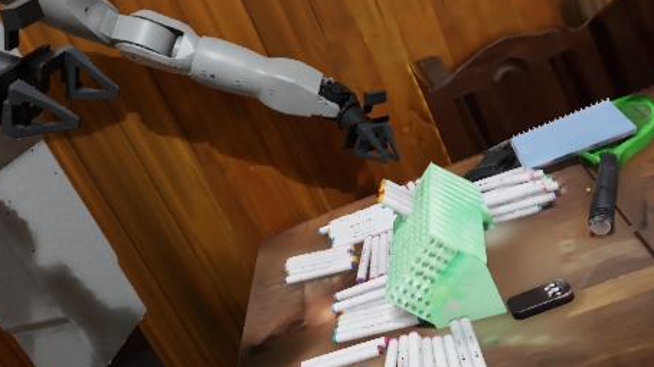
Distance of the black remote control near (539, 297) relative to the spot at pixel (640, 137), in feet?

1.5 feet

ok so the blue spiral notebook near (546, 146) and the black remote control near (539, 297), which one is further away from the camera in this shot

the blue spiral notebook

Give the depth of the green grid organizer near (428, 268) relative to the camera. Use feet.

3.3 feet

Can you tell me whether the spot at pixel (102, 320) or the spot at pixel (578, 76) is closer to the camera?

the spot at pixel (102, 320)

Does the camera see the spot at pixel (597, 84) from a shorter distance than the spot at pixel (640, 137)? Return a boolean.

false

Which object lies further away from the lens, the spot at pixel (383, 218) or the spot at pixel (473, 114)?

the spot at pixel (473, 114)

For this image, determine the depth of the spot at pixel (468, 323). Use feet.

3.3 feet

